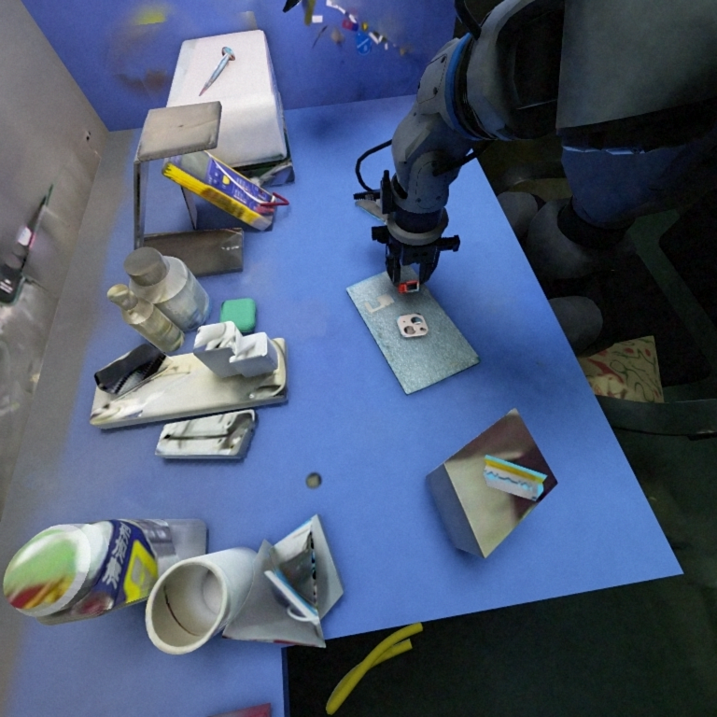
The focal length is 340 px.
**i need the depth for the light grey sheet @ (428,358)
(in centimetres) Number only.**
41.9

**Is the stand @ (211,248) farther from the camera than the long cream-white block @ (252,375)? (Y/N)**
Y

**For this image, determine the depth of the white tube @ (261,610). (in centimetres) Number only.**
27.7

**What's the range from the camera to the small box @ (466,490) in centimetres? Number only.**
26.2

**Please compare the spot at pixel (488,444) and the spot at pixel (282,183) and say which is nearer to the camera.**
spot at pixel (488,444)

